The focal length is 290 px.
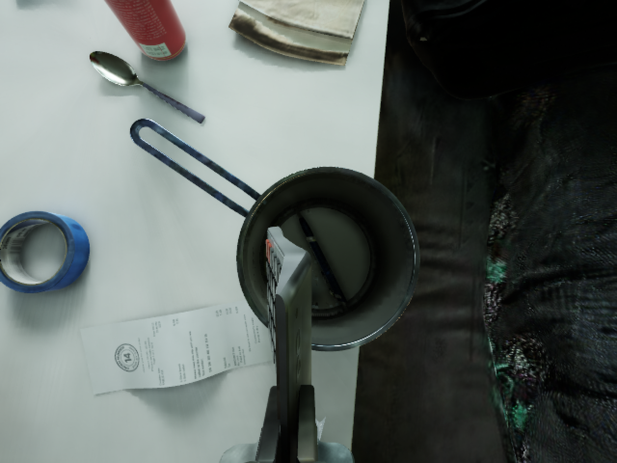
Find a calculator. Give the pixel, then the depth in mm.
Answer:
(296, 322), 113 mm

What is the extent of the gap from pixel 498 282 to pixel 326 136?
465 mm

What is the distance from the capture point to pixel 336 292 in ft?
1.16

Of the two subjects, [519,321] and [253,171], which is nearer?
[253,171]

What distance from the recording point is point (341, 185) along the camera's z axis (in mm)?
310

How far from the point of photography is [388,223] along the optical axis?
0.31 meters

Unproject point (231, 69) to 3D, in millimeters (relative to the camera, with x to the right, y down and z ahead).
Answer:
(-106, -223, 394)

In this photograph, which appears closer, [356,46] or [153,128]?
[153,128]

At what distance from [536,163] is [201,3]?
2.020 feet

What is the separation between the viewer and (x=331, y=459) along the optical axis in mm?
95

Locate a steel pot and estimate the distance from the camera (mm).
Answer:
[363,214], 364 mm

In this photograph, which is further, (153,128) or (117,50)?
(117,50)

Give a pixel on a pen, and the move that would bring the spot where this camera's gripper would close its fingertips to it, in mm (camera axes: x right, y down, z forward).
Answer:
(337, 296), offset (44, 2, 224)

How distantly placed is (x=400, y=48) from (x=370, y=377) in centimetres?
70.7

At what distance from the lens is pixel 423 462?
55.1 cm

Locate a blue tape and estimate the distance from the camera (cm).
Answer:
[30,219], 33.6 cm

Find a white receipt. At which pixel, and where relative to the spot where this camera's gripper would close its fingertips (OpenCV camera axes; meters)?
(153, 352), offset (-0.176, 0.065, 0.208)

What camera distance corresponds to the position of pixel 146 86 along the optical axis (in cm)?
37.4

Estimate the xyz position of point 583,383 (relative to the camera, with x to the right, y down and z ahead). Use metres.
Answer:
(0.438, 0.242, 0.455)

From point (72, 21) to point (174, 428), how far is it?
1.806 ft

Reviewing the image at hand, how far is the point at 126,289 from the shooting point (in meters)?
0.36

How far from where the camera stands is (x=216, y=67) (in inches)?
15.49
